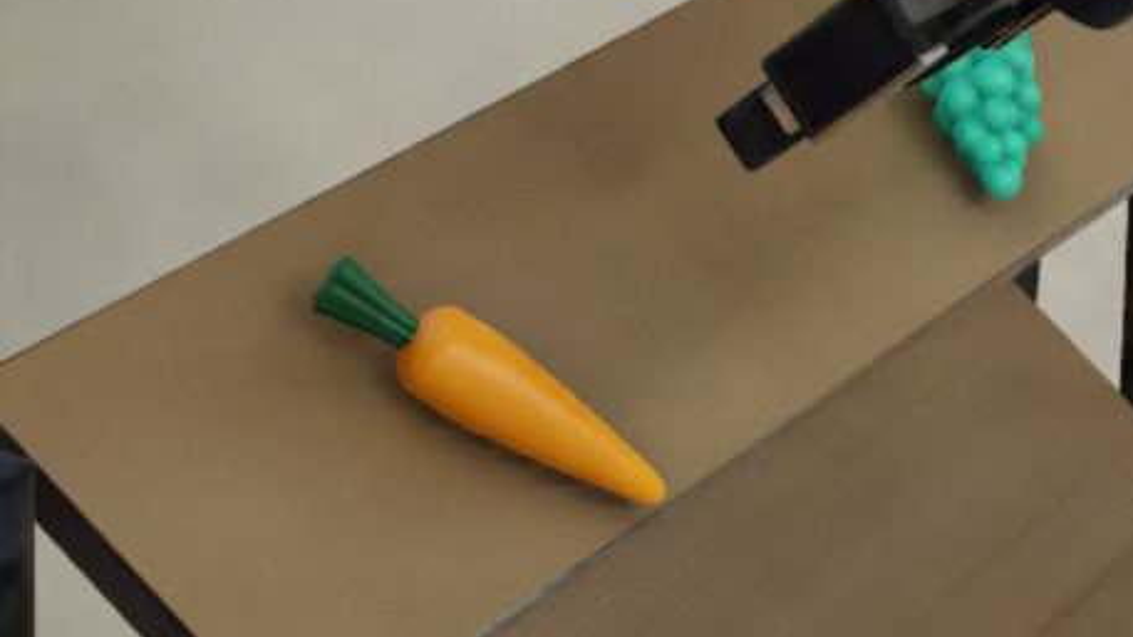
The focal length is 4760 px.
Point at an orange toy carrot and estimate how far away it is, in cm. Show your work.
Pixel: (482, 392)
Endpoints: (325, 276), (661, 500)
Size in pixels = √((661 - 325)² + (500 - 276)²) = 404 px
Physical size ≈ 12.9 cm
Depth = focal length · physical size / size in pixels = 4760 · 12.9 / 404 = 152.0 cm
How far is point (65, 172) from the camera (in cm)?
274.5
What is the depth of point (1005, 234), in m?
1.71
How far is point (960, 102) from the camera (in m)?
1.71
